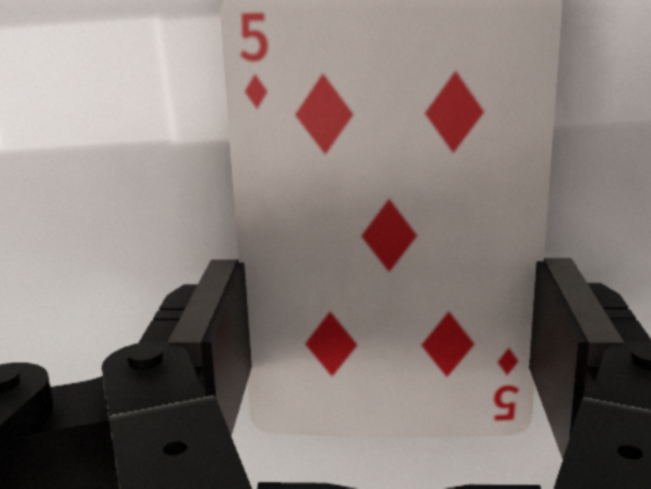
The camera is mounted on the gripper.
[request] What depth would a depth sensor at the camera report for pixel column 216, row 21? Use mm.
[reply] 155mm.
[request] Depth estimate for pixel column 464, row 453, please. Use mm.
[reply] 187mm.
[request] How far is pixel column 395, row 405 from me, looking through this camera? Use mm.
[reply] 157mm.
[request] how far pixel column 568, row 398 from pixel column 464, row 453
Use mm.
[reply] 69mm.
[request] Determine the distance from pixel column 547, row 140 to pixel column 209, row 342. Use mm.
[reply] 66mm.
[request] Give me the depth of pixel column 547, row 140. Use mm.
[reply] 138mm.
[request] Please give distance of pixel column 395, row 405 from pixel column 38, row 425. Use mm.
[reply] 72mm.
